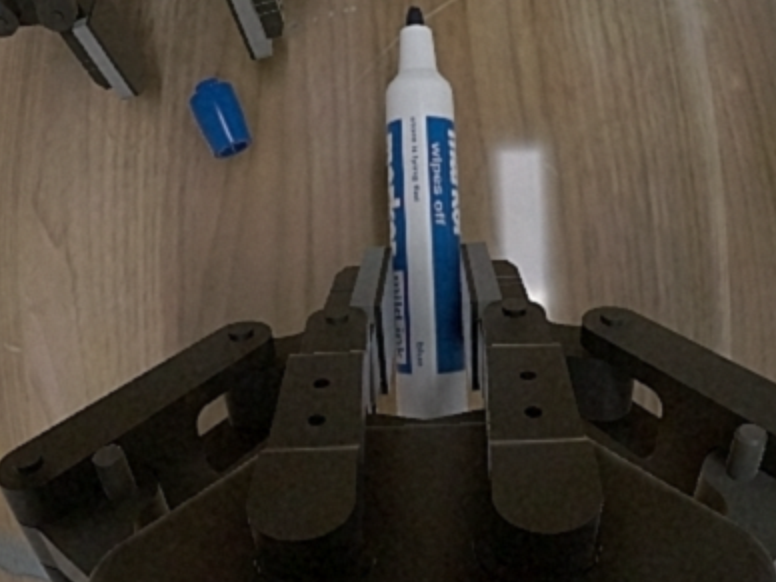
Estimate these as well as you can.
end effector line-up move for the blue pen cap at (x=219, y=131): Left 7.4 centimetres, up 2.9 centimetres.
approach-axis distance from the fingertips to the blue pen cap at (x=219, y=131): 6.6 centimetres.
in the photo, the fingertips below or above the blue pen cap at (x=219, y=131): Below.
